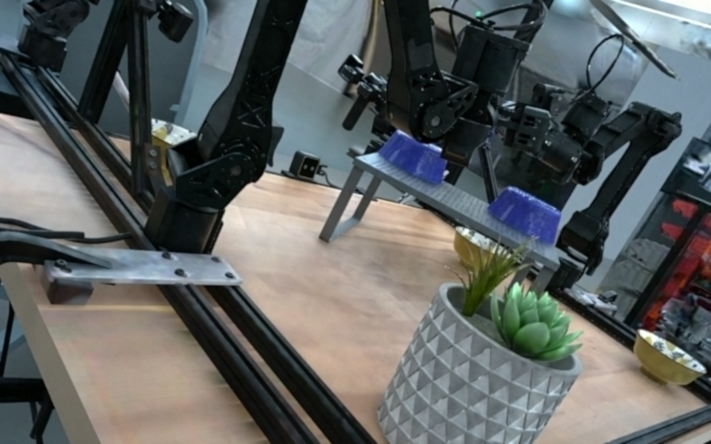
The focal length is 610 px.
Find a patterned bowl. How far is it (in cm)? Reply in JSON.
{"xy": [664, 363], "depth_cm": 99.2}
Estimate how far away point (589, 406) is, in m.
0.792
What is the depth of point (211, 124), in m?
0.599
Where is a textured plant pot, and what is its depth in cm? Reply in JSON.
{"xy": [516, 372], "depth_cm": 45.3}
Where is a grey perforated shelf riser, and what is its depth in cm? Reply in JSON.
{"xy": [380, 166], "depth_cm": 90.4}
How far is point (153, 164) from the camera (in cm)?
72.6
